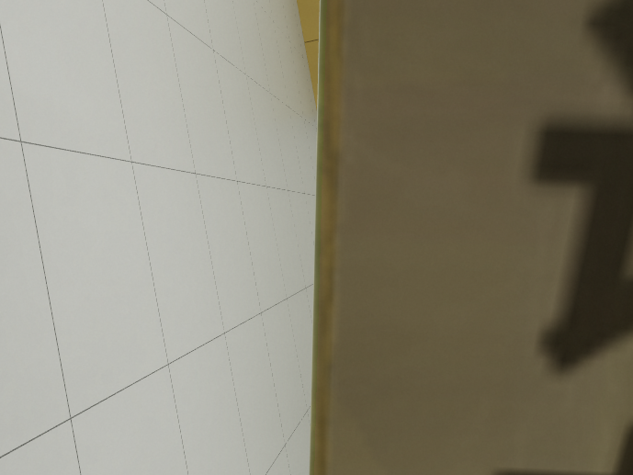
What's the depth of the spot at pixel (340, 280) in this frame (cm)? Around 3.3 cm.
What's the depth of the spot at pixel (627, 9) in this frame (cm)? Around 2.7 cm.
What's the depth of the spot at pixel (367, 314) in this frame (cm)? Around 3.4 cm.
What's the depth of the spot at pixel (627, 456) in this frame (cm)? Around 3.7 cm.
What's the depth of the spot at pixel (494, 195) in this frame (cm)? Around 3.1 cm.
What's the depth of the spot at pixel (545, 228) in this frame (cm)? Around 3.1 cm.
